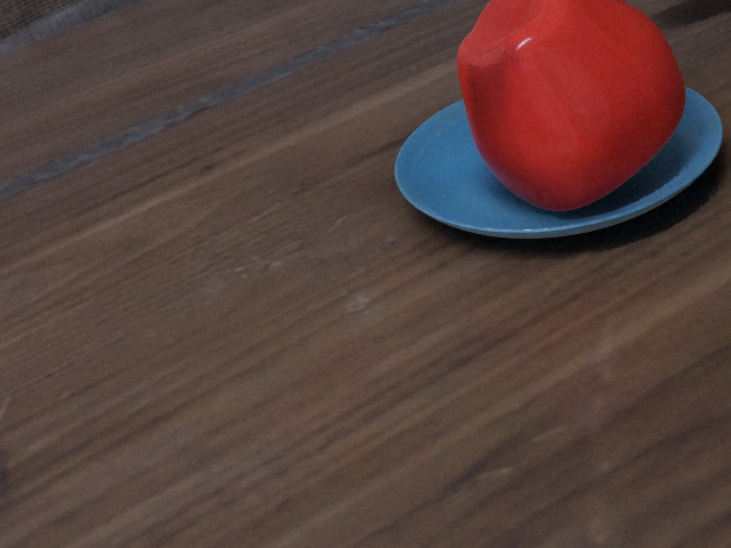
> How far off is the red apple at pixel 522,65 from whoever took this picture, in centimeters? Format: JSON
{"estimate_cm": 19.0}
> How far off is the spot at pixel 21,520 from whoever took this picture, in centimeters? Format: JSON
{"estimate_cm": 17.9}
> How far off is the spot at pixel 79,338 from whoever took this picture, in centimeters? Format: JSON
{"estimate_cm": 23.4}
> How far off is the spot at pixel 544,1 from whoever took this picture, in centimeters? Format: JSON
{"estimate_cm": 19.3}
